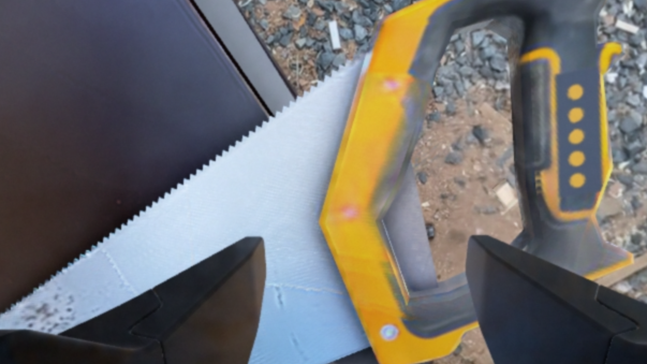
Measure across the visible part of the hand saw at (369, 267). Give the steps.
Real span ≈ 12.9 cm
Edges: (289, 107), (418, 363)
Span in the image = √((418 − 289)² + (363 − 107)²) = 287 px
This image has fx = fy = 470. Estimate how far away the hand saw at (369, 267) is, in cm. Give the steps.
Distance = focal length × real span ÷ span in the image = 470 × 12.9 ÷ 287 = 21.1 cm
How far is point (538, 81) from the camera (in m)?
0.189
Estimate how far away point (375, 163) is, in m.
0.198
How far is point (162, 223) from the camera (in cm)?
21.7
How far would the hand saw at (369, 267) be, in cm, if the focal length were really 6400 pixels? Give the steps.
Distance = focal length × real span ÷ span in the image = 6400 × 12.9 ÷ 287 = 287.7 cm
